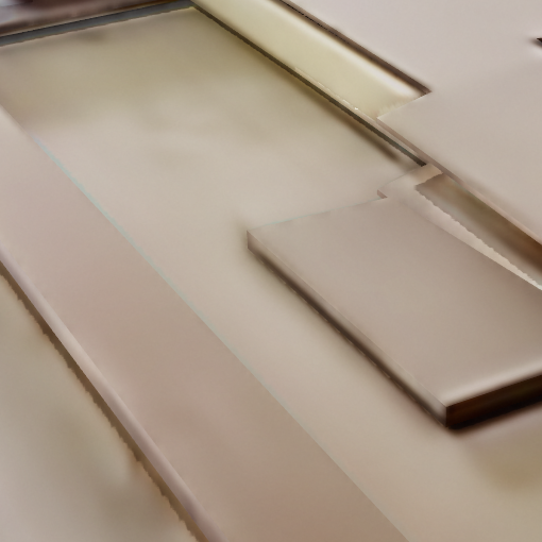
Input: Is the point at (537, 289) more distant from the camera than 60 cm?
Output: Yes
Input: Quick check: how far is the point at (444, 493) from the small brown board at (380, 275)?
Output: 18.5 cm
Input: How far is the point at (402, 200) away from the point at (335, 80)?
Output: 17.2 cm
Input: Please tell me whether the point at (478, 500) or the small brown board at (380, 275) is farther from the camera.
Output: The small brown board at (380, 275)
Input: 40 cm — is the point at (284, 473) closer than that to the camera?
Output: No
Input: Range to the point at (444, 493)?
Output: 73.9 cm
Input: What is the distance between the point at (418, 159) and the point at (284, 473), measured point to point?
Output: 42.8 cm
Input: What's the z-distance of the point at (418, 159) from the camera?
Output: 104.8 cm
